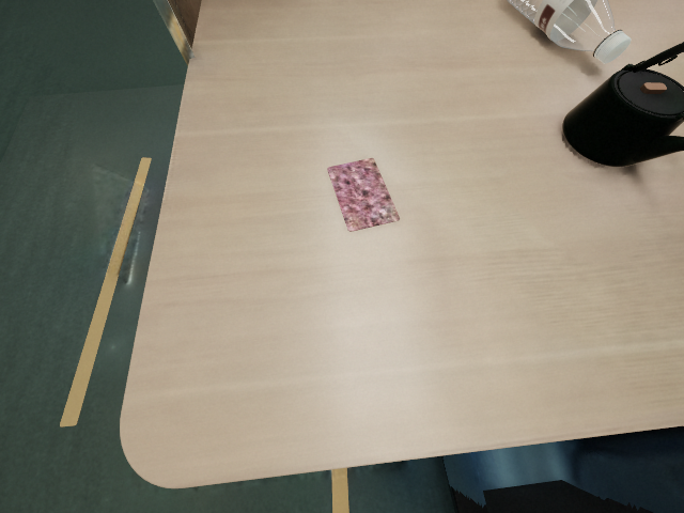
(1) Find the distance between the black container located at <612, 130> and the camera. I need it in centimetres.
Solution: 28.2 cm
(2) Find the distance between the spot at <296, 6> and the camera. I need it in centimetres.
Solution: 42.9 cm
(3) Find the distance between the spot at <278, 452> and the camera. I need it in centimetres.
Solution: 19.8 cm
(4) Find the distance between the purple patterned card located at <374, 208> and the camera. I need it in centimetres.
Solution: 28.1 cm
